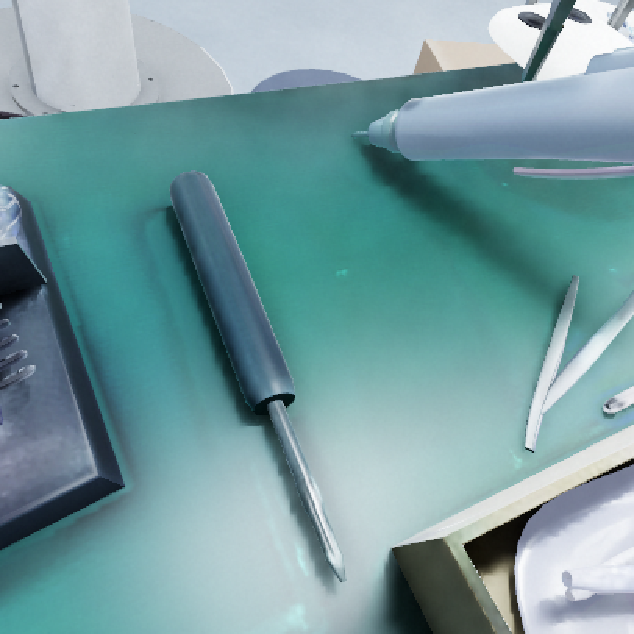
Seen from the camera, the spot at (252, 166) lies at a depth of 32.9 cm.
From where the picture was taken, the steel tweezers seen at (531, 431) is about 25.0 cm away.
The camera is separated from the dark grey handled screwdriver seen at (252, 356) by 22.5 cm.
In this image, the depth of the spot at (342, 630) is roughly 18.7 cm.
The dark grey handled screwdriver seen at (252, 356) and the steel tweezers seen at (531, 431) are 13.5 cm apart.
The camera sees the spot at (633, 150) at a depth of 23.0 cm.
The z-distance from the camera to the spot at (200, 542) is 19.7 cm.
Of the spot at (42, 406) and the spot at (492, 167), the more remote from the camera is the spot at (492, 167).
